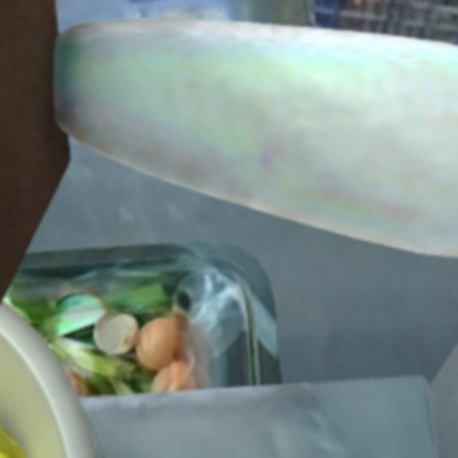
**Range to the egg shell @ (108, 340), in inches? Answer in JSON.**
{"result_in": 33.5}

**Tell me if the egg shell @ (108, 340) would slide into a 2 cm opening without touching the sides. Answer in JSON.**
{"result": false}

